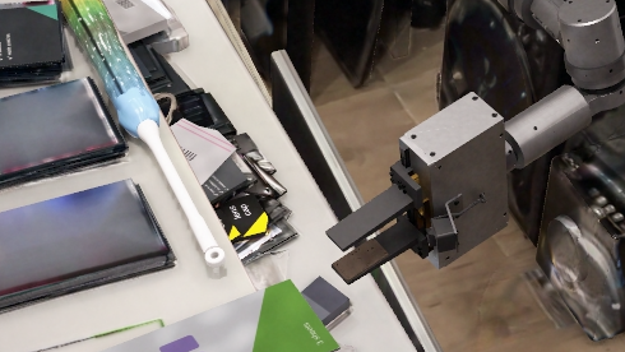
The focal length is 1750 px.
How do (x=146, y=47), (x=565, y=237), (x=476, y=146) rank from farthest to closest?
1. (x=565, y=237)
2. (x=146, y=47)
3. (x=476, y=146)

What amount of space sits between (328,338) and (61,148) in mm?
326

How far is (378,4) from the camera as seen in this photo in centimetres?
336.0

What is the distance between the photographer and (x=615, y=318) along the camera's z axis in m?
2.997

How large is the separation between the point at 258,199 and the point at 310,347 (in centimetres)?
57.9

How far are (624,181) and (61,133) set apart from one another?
1.500m

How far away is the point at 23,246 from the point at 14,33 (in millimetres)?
274

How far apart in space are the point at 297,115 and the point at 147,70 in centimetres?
43.4

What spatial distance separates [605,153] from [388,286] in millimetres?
800

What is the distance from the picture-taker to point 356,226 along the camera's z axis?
1.518m

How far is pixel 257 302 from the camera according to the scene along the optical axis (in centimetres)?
153.2

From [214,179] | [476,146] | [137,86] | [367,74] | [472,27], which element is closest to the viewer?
[476,146]

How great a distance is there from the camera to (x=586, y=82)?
62.89 inches

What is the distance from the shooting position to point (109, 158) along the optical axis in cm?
165.8

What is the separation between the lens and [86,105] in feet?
5.510

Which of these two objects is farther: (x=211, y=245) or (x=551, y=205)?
(x=551, y=205)

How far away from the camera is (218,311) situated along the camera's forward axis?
4.999ft

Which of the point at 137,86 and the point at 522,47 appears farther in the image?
the point at 522,47

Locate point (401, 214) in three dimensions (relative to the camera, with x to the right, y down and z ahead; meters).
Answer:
(0.077, 0.034, 1.527)

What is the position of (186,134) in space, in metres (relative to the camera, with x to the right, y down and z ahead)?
(-0.150, -0.050, 2.090)

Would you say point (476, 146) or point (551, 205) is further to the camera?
point (551, 205)

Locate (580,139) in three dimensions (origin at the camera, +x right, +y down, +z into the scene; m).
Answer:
(0.464, -0.063, 3.024)

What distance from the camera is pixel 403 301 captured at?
2293 mm
